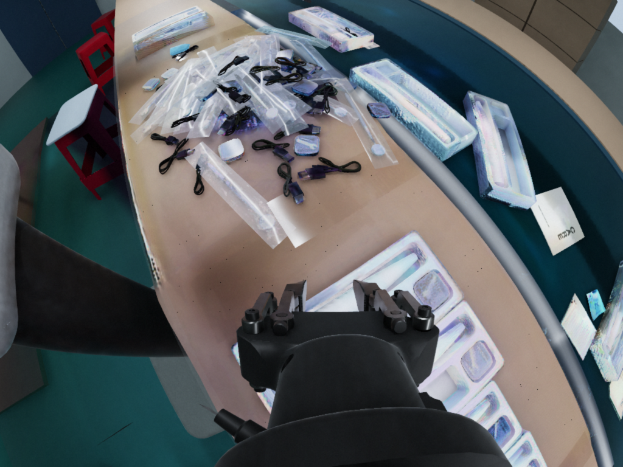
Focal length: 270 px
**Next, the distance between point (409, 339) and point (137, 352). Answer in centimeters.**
41.3 centimeters.

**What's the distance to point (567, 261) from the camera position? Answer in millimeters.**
343 millimeters.

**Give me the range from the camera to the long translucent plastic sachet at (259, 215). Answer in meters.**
0.362 meters.

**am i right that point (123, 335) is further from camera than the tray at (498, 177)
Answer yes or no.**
No.

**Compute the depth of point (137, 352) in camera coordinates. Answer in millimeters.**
337 millimeters.

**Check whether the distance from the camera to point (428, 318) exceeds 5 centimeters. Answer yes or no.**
Yes.

